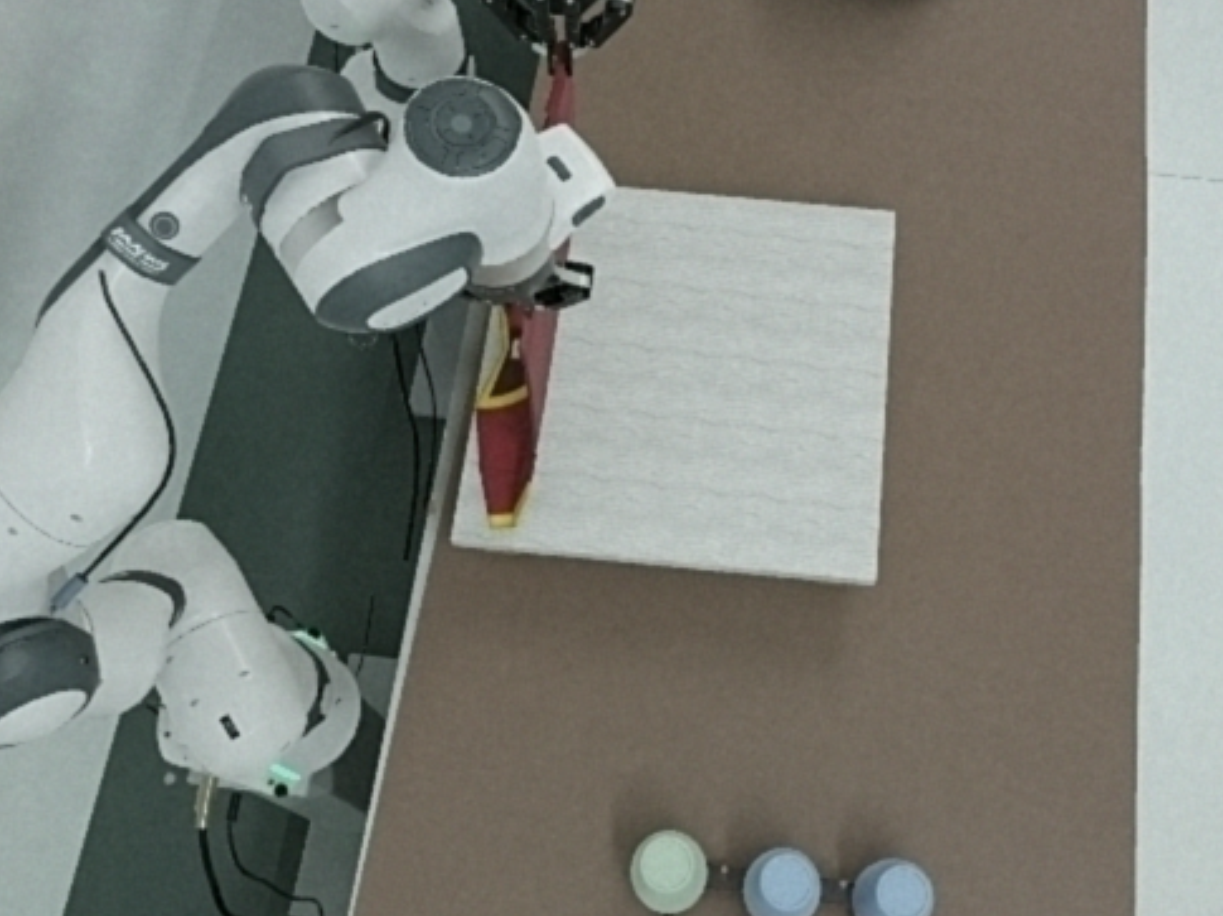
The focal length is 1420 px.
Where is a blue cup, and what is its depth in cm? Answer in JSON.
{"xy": [770, 894], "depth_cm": 134.4}
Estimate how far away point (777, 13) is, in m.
1.917
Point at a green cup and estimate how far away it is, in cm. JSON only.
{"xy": [664, 881], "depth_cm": 134.7}
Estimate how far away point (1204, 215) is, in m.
1.791
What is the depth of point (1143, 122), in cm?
184.9
